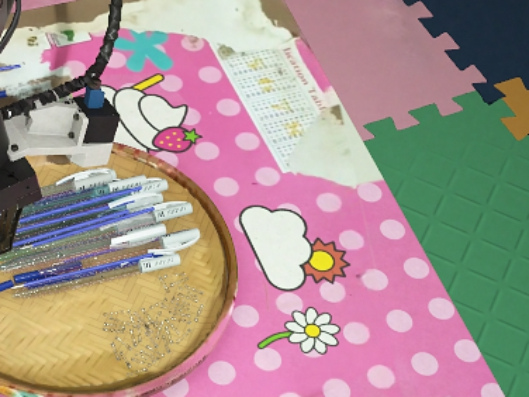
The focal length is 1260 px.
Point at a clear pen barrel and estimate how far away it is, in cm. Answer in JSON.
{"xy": [120, 238], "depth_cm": 103.9}
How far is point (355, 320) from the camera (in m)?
1.041
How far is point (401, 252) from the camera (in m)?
1.088
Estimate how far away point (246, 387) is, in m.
0.992
